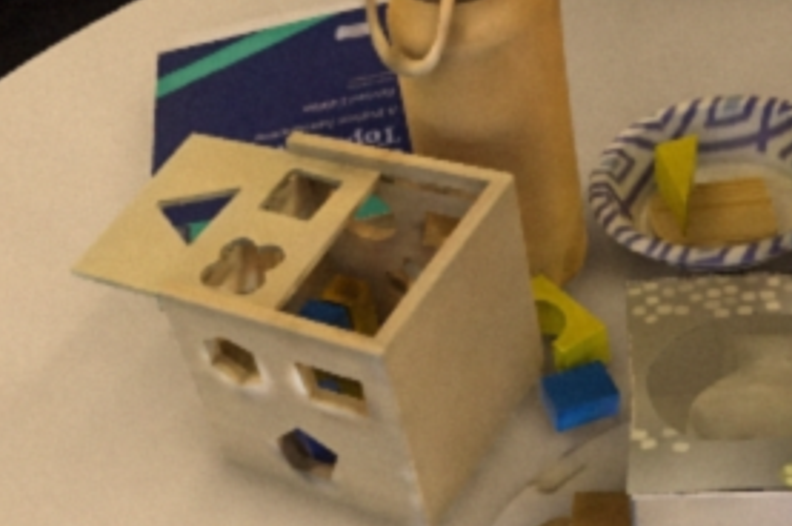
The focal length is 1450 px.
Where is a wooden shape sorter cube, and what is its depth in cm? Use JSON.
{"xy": [427, 421], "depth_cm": 73.8}
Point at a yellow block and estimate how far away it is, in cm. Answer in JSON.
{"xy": [576, 333], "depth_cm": 80.8}
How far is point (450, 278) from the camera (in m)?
0.72
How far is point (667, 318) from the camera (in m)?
0.59
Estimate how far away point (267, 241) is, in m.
0.78
